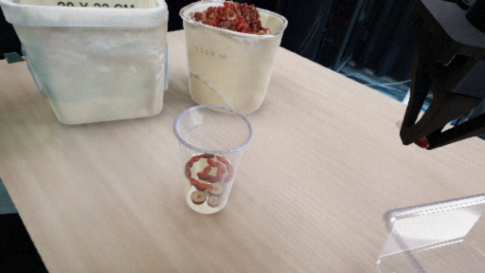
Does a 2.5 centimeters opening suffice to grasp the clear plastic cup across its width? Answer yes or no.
no
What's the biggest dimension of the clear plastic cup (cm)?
I make the clear plastic cup about 10.2 centimeters.
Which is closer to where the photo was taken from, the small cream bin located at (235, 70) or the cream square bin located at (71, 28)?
The cream square bin is in front.
